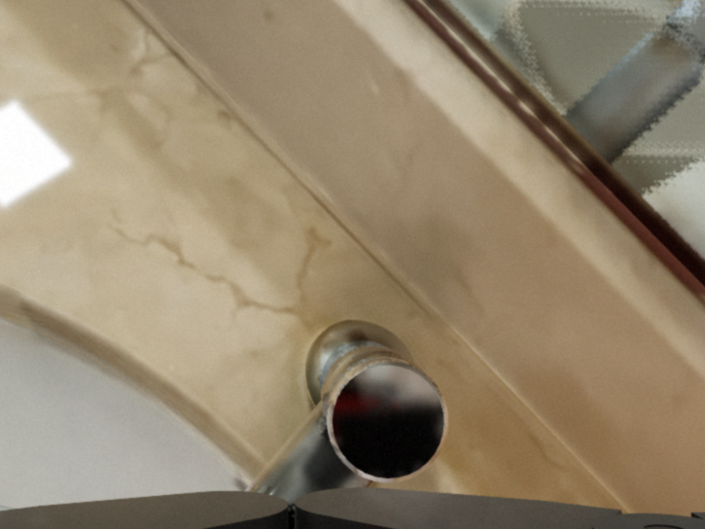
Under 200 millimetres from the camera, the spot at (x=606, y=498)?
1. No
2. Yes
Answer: 1
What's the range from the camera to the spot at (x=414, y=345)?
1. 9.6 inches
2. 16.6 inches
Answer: 2
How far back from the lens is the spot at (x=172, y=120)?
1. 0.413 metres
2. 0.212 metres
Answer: 1
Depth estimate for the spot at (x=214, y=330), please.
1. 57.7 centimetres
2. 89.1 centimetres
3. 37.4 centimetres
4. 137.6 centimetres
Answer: 3
